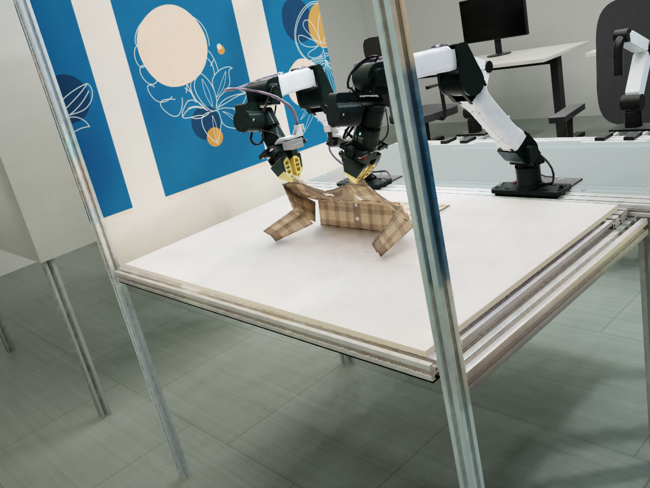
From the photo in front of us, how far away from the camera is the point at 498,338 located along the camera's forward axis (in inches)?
43.04

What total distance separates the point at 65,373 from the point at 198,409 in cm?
93.8

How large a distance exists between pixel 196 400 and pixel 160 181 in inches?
39.38

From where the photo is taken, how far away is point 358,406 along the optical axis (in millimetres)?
2279

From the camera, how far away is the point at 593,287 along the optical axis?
8.997 feet

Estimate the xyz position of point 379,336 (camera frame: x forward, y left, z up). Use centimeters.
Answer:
(111.7, -9.5, -16.1)

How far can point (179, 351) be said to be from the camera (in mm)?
3023

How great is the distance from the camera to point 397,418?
216.5 centimetres

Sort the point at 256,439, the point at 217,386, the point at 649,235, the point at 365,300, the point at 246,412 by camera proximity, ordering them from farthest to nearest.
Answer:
the point at 217,386, the point at 246,412, the point at 256,439, the point at 649,235, the point at 365,300

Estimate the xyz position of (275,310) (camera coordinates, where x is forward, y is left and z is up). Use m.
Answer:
(1.336, 0.103, -0.139)

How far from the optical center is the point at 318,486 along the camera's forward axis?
1932 millimetres

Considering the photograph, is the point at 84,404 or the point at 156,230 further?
the point at 84,404

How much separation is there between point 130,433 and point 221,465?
0.498 metres

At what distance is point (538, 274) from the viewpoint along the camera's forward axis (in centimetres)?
126.1

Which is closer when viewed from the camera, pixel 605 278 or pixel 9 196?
pixel 9 196

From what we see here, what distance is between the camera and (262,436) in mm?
2231

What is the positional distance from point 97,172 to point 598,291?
2.040m
